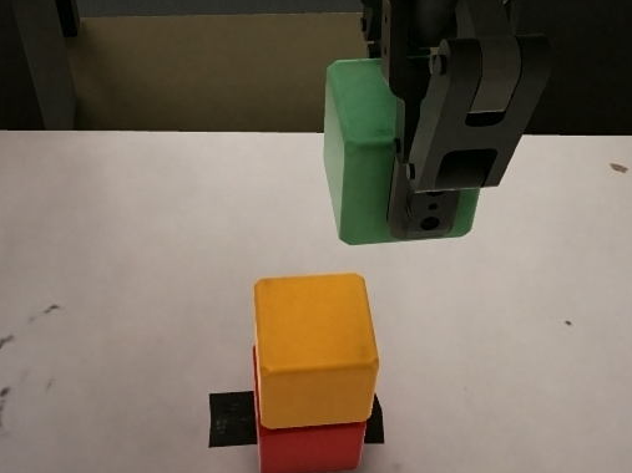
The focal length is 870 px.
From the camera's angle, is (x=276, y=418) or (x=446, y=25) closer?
(x=446, y=25)

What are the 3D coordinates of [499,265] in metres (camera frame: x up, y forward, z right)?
(-0.017, 0.501, 0.106)

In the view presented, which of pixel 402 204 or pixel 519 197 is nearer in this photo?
pixel 402 204

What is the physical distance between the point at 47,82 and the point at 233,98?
0.194 m

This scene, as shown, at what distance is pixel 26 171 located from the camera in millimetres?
535

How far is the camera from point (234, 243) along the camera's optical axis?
19.86 inches

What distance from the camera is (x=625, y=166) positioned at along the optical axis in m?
0.557

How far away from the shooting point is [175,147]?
1.814ft

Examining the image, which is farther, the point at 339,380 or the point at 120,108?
the point at 120,108

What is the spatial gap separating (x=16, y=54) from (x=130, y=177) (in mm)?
157

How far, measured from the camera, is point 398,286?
1.603 ft

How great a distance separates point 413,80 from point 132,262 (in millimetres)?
285

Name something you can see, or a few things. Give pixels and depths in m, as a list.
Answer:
- red block (292, 452): 0.393 m
- yellow block (306, 366): 0.343 m

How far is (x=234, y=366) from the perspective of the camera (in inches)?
17.79

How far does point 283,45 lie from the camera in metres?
0.885

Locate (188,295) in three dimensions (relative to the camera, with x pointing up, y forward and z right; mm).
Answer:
(-33, 480, -70)

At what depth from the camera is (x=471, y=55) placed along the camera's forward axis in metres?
0.199

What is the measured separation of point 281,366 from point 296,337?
1.5 centimetres
